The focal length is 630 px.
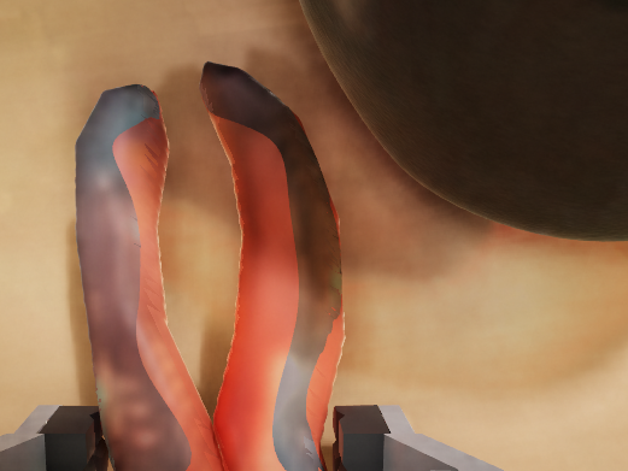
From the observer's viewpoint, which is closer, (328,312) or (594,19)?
(594,19)

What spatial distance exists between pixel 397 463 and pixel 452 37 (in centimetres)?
8.0

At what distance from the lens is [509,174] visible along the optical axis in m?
0.147

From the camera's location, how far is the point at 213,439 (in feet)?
0.452

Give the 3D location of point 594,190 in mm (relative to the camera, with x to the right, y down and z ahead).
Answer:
(60, -10, 142)

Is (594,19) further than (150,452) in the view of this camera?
No

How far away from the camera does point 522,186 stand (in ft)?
0.491

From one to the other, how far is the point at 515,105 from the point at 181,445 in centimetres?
9.6

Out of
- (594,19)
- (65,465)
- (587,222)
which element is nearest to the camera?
(594,19)

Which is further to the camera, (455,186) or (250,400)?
(455,186)

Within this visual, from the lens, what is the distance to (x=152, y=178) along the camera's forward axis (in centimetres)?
14.4

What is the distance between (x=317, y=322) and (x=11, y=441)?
0.066 m

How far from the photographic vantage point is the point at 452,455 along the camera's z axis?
11.7 cm

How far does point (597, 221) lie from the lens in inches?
6.11

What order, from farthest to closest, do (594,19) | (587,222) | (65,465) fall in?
(587,222), (65,465), (594,19)

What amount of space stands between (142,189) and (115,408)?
0.049m

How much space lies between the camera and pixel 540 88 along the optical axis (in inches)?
4.64

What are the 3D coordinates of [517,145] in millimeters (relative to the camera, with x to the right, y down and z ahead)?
(42, -19, 136)

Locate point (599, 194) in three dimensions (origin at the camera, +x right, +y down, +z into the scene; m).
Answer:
(0.061, -0.009, 0.143)

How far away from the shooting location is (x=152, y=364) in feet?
0.439

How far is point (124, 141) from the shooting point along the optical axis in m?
0.140
